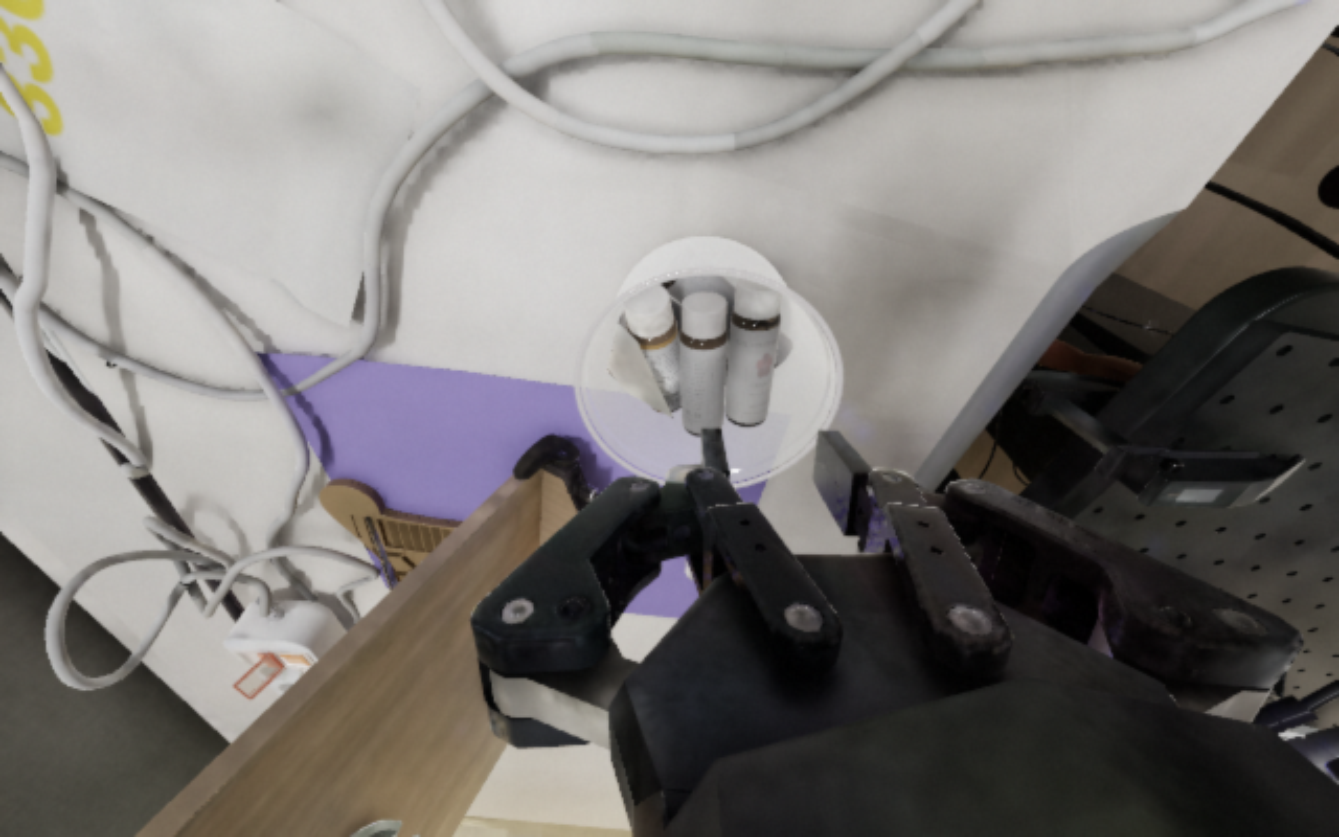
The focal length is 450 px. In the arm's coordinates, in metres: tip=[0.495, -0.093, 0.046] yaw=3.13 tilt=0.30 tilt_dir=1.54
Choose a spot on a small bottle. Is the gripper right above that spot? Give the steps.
Small bottle: at (752, 411)
Where the gripper would land: (748, 367)
Error right in the picture ≈ 0.004 m
Error up in the picture ≈ -0.027 m
Picture right, in the arm's axes = (cos(yaw), sin(yaw)) = (cos(3.13), sin(3.13)) = (-1.000, 0.012)
Picture up, in the arm's axes = (-sin(yaw), cos(yaw)) = (-0.012, -1.000)
Move = error right × picture right + error up × picture up = 0.004 × (-1.000, 0.012) + (-0.027) × (-0.012, -1.000) = (-0.004, 0.027) m
Target = tip + move = (0.495, -0.093) + (-0.004, 0.027) = (0.491, -0.066) m
Length of the move = √((-0.004)² + 0.027²) = 0.027 m
Lined up (within 0.02 m)? 0.027 ≥ 0.02, so no
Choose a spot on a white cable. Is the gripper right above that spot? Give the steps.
White cable: at (373, 233)
Where the gripper would land: (748, 367)
Error right in the picture ≈ -0.180 m
Error up in the picture ≈ 0.056 m
Picture right, in the arm's axes = (cos(yaw), sin(yaw)) = (cos(3.13), sin(3.13)) = (-1.000, 0.012)
Picture up, in the arm's axes = (-sin(yaw), cos(yaw)) = (-0.012, -1.000)
Move = error right × picture right + error up × picture up = -0.180 × (-1.000, 0.012) + 0.056 × (-0.012, -1.000) = (0.179, -0.058) m
Target = tip + move = (0.495, -0.093) + (0.179, -0.058) = (0.674, -0.151) m
Length of the move = √(0.179² + (-0.058)²) = 0.188 m
Lined up (within 0.02 m)? 0.188 ≥ 0.02, so no
